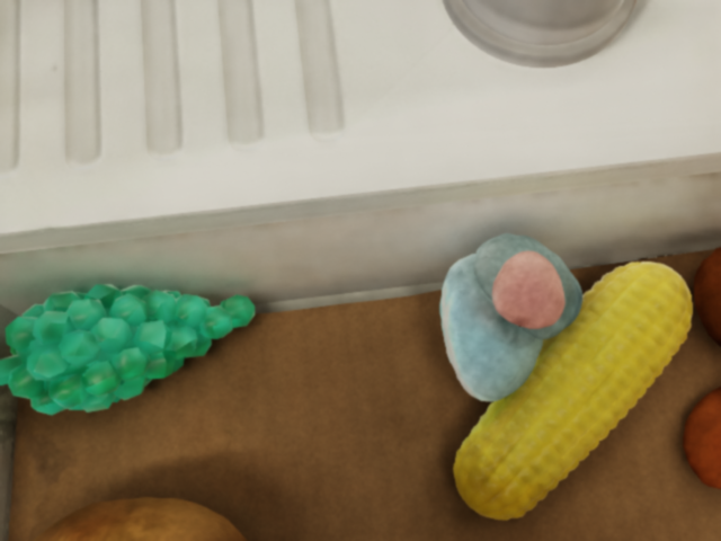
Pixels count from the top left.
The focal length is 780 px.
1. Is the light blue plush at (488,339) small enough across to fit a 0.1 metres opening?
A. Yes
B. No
A.
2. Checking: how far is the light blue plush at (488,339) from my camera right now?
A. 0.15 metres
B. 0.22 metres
B.
